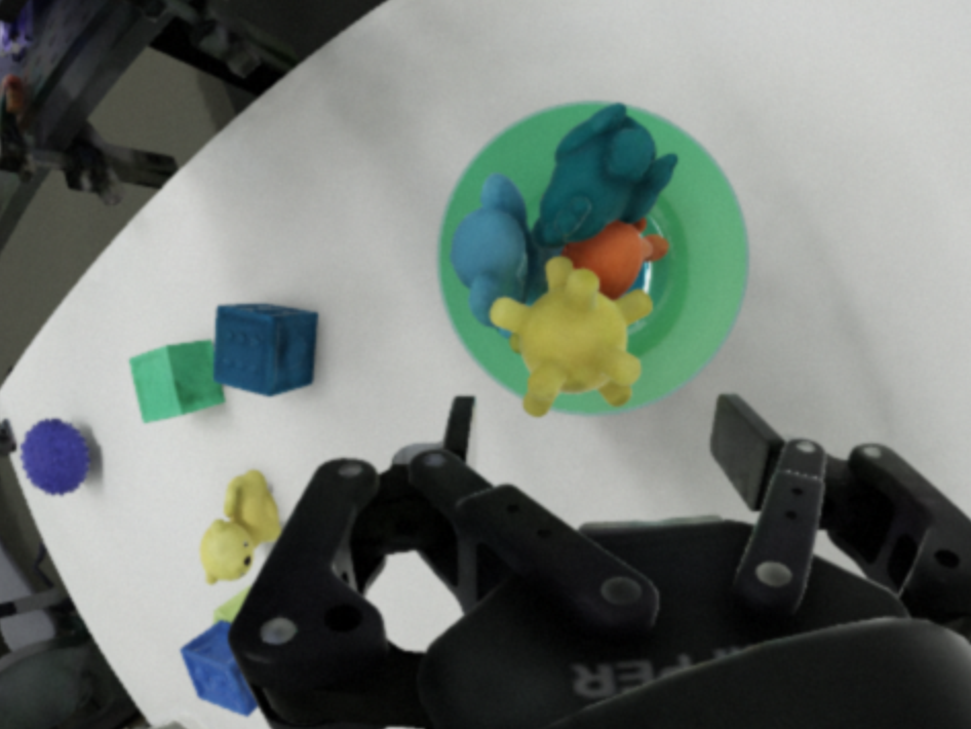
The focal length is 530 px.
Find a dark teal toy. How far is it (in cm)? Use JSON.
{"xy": [610, 159], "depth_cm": 22.0}
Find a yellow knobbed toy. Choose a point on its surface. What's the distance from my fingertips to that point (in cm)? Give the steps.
Where the fingertips would meet: at (595, 410), depth ≈ 16.9 cm
Yellow knobbed toy: at (561, 350), depth ≈ 21.2 cm
Forward = object depth − fingertip depth = 21.2 − 16.9 = 4.3 cm
Right of the fingertips ≈ -0.5 cm
Down from the fingertips ≈ -1.7 cm
Straight-line distance = √(forward² + right² + down²) = √(4.3² + (-0.5)² + (-1.7)²) = 4.7 cm
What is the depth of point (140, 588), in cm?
45.5
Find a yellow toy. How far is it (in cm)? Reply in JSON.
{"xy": [251, 508], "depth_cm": 36.4}
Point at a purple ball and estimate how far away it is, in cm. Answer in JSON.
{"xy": [62, 465], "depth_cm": 40.1}
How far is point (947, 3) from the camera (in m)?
0.24
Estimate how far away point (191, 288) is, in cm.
40.6
